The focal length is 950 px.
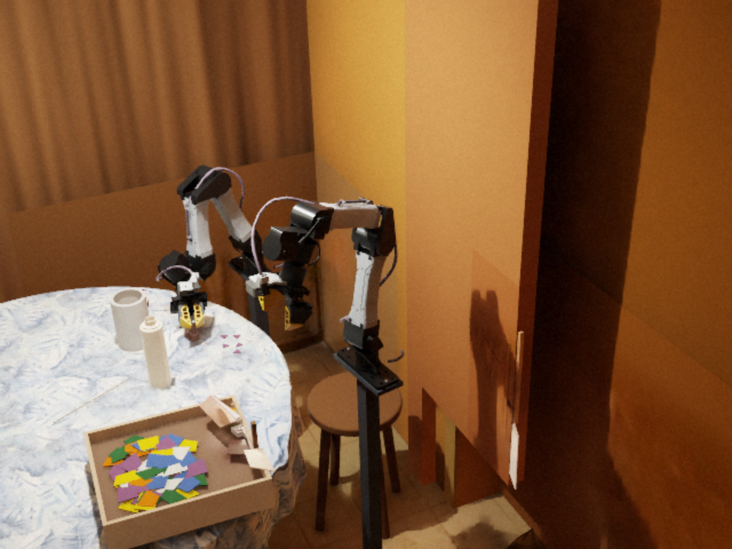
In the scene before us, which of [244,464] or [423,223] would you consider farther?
[423,223]

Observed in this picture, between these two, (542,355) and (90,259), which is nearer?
(542,355)

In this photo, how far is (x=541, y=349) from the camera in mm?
2697

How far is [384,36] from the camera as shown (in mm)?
2760

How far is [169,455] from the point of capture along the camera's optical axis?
2153 millimetres

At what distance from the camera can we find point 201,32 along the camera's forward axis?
124.22 inches

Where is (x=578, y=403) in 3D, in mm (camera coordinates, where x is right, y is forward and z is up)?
(576, 2586, -349)

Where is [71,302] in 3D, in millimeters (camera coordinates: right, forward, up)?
(-881, 2851, -84)

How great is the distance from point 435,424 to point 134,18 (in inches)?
63.90

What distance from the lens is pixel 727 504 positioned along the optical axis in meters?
2.112

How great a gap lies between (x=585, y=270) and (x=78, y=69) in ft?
5.659

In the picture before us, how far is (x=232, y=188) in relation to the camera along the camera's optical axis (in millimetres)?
3465

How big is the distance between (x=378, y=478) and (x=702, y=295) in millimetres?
1086

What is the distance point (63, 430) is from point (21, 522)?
1.006 ft

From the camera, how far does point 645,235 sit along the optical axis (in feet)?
7.066

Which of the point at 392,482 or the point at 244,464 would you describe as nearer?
the point at 244,464

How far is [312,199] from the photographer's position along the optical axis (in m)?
3.633

